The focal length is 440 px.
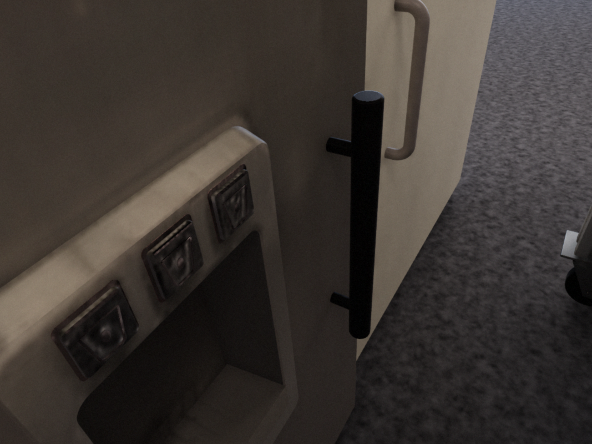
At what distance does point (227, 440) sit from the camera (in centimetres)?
22.7

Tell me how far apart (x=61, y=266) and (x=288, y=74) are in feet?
0.381

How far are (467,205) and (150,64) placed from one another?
2.415 feet

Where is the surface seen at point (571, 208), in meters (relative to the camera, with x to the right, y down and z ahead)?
(0.458, -0.023, 0.749)

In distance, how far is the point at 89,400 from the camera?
6.90 inches

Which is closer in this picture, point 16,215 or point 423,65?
point 16,215

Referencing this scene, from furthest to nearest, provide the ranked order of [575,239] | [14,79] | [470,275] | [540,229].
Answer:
1. [540,229]
2. [470,275]
3. [575,239]
4. [14,79]

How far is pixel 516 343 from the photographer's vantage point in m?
0.554

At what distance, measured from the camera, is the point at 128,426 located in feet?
0.662

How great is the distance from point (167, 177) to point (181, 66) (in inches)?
1.31

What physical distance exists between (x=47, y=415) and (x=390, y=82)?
0.318 meters

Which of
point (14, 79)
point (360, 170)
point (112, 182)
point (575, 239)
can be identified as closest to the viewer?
point (14, 79)

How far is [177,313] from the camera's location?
21.0cm

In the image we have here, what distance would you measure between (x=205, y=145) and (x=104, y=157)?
0.039m

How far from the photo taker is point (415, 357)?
1.797 feet

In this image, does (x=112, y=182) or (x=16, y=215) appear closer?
(x=16, y=215)

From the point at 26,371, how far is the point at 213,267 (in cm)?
6.7

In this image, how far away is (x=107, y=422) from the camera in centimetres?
18.8

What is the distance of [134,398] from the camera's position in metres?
0.199

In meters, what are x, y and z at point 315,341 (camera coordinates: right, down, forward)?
(0.014, 0.082, 0.305)

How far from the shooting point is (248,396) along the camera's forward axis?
0.804 ft

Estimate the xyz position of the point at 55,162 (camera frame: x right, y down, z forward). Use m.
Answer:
(-0.058, -0.014, 0.104)
